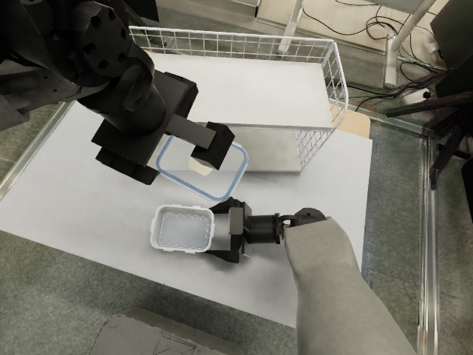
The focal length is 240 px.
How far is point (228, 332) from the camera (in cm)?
101.9
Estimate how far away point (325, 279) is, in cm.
27.1
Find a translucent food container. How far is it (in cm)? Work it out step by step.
Location: (168, 228)
Edges: (150, 225), (214, 231)
Apparent size = sqrt((214 - 150)^2 + (231 - 225)^2) = 64 px
True size: about 13.0 cm
Depth = focal length * true size / apparent size = 240 * 13.0 / 64 = 48.8 cm
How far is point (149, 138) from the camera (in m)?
0.256
